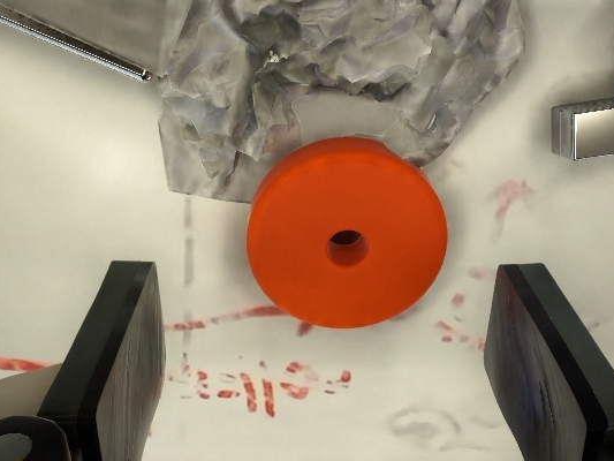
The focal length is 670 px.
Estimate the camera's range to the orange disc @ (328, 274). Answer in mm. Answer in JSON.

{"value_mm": 125}

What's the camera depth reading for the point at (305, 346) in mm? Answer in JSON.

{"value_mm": 144}

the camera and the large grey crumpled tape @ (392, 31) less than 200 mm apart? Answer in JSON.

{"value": true}

